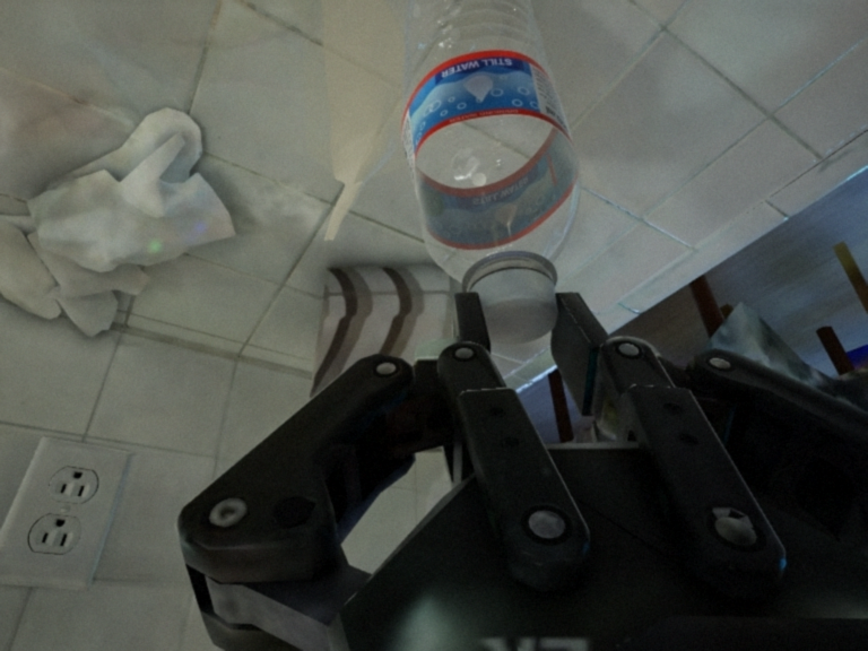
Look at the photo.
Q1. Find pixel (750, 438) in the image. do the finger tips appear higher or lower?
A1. The finger tips are higher in the image.

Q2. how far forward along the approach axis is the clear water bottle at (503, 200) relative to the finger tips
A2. 14 millimetres along the approach axis.

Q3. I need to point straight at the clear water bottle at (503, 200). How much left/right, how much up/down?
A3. 3 millimetres left and 35 millimetres up, roughly.

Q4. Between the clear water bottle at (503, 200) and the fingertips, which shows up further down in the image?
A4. The fingertips are further down in the image.

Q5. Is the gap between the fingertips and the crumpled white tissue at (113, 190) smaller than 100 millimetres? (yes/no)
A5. No.

